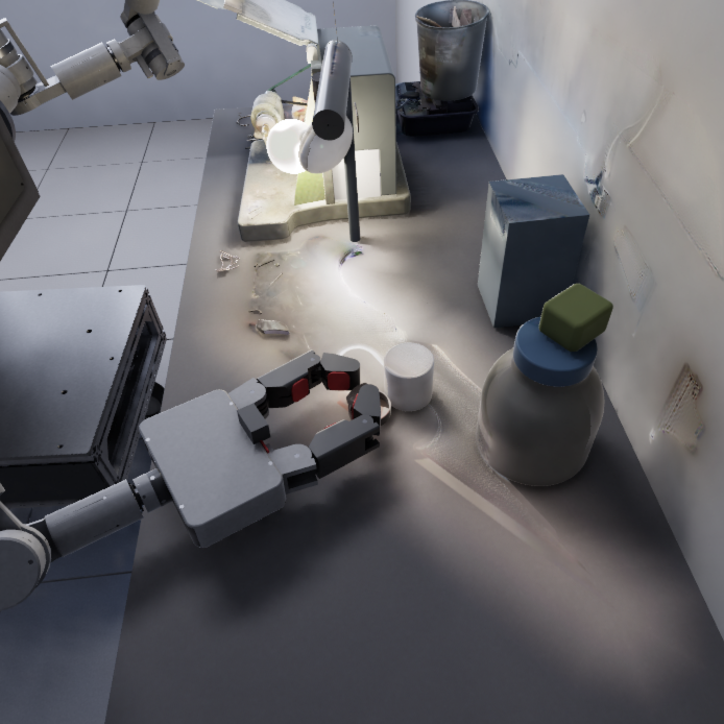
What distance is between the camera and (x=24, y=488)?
1.29m

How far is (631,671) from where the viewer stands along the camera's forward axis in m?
0.61

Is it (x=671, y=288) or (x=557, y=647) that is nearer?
(x=557, y=647)

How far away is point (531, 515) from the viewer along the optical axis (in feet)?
2.42

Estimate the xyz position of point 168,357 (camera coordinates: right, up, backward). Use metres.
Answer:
(-0.609, 0.015, -1.966)

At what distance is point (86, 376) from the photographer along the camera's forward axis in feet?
4.44

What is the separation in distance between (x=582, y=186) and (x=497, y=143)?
491 millimetres

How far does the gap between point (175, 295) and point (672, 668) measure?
1.92m

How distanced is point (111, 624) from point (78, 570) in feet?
0.57

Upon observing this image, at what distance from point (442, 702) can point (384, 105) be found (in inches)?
35.21

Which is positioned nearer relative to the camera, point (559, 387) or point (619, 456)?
point (559, 387)

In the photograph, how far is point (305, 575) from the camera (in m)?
0.70

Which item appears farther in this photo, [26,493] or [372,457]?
[26,493]

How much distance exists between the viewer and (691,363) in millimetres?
646

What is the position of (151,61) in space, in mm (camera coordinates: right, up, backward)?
(-469, 675, -1405)

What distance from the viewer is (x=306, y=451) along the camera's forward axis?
72.1 centimetres

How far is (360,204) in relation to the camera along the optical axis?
1.17 meters

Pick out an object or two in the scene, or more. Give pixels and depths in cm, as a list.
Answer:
- olive green block (564, 322): 64.7 cm
- grey bucket (462, 42): 128.5 cm
- polishing machine shield (250, 7): 98.0 cm
- dark grey cylinder (324, 123): 80.6 cm
- blue-grey carton (521, 220): 82.7 cm
- large jar (545, 415): 68.0 cm
